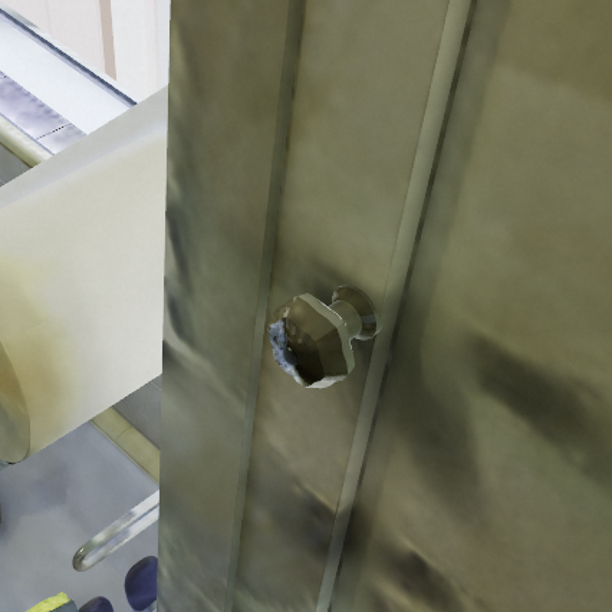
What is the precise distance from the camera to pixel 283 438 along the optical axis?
1.349 feet

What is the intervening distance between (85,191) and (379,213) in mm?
221

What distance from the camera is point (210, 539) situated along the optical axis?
48.9 cm

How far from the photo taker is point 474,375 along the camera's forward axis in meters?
0.336

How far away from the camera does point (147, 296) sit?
1.633 feet

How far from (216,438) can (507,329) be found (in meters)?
0.160

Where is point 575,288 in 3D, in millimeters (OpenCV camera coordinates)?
(67, -4, 294)

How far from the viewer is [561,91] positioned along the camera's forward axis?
0.886ft

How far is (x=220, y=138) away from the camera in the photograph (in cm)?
35.0

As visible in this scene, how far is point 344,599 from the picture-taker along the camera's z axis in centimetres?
45.3

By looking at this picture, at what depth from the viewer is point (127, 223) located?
1.638ft

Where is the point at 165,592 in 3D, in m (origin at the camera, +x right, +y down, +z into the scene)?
(-0.069, 0.142, 0.554)

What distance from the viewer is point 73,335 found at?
0.475 m

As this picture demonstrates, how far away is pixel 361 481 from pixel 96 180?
0.643 ft

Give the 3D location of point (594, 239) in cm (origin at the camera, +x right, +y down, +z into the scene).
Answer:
(6.9, -1.6, 28.3)
